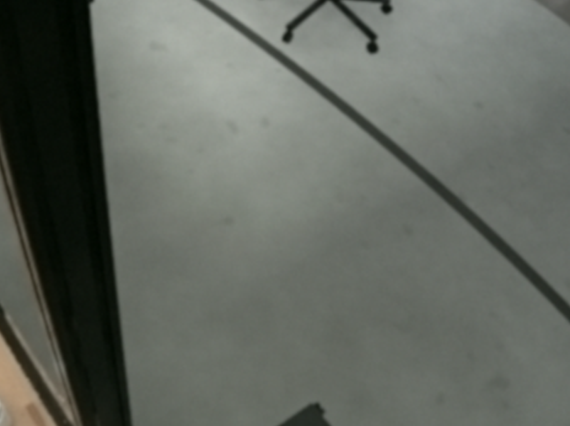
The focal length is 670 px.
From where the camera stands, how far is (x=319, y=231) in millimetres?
2141

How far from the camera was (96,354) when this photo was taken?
1.197 ft

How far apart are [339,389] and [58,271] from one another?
5.204 ft

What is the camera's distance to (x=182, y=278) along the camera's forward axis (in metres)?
1.95

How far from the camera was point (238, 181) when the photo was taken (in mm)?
2230

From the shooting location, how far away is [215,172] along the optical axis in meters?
2.24

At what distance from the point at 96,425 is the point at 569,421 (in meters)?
1.78

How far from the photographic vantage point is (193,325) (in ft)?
6.07

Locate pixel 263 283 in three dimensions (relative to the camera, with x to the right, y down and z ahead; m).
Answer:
(-0.063, 0.211, 1.979)

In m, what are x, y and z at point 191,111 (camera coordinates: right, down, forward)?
(-0.336, -0.375, 2.420)

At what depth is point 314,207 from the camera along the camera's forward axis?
2.20 meters

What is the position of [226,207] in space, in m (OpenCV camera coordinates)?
(-0.187, -0.016, 2.147)

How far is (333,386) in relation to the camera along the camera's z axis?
179.6cm

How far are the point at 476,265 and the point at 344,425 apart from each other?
755 mm

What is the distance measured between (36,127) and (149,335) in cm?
165.2

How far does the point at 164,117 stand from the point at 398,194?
0.88 m

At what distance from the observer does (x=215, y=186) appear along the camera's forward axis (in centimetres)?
220.0
